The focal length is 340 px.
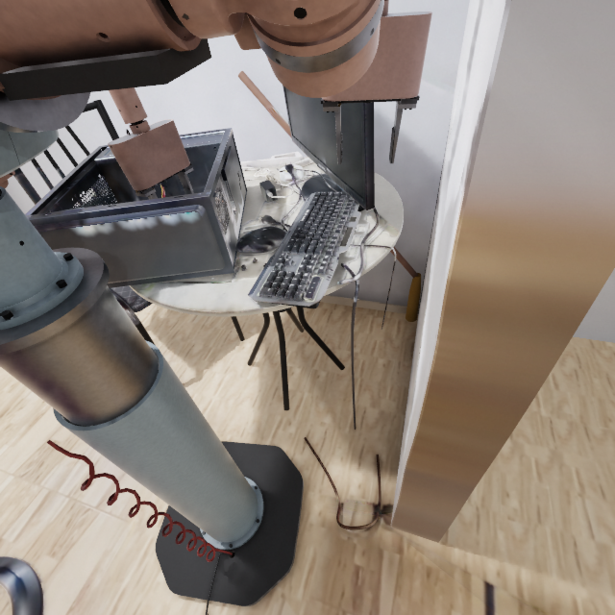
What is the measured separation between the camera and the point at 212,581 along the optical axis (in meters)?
0.974

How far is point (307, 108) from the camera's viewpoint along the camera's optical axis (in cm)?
92.0

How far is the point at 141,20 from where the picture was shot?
183 mm

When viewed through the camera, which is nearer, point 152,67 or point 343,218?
point 152,67

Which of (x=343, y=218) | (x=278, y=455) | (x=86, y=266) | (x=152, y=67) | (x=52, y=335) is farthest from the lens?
(x=278, y=455)

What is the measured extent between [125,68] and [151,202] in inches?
20.49

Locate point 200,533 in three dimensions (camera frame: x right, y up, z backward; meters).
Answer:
(-0.339, -0.715, -1.067)

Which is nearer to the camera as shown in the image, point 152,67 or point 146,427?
point 152,67

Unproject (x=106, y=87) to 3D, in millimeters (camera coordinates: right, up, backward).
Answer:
(-123, 135, -207)

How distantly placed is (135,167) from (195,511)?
784 mm

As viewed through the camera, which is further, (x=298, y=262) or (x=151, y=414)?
(x=298, y=262)

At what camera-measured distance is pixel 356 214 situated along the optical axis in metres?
0.869

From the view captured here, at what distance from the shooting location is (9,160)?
28.6 centimetres

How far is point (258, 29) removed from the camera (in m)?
0.207

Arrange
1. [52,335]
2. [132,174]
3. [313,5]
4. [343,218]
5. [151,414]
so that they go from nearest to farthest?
[313,5] < [52,335] < [151,414] < [132,174] < [343,218]

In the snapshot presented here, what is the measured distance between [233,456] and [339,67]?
1.261 m

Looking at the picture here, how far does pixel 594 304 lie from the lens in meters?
1.358

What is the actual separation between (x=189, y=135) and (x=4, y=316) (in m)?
0.780

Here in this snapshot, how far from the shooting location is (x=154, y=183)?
72.3 cm

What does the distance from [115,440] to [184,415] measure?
122 mm

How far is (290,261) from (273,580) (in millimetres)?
909

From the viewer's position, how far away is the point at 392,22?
443mm

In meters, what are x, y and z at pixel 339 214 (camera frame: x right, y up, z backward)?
(0.084, 0.242, -0.883)
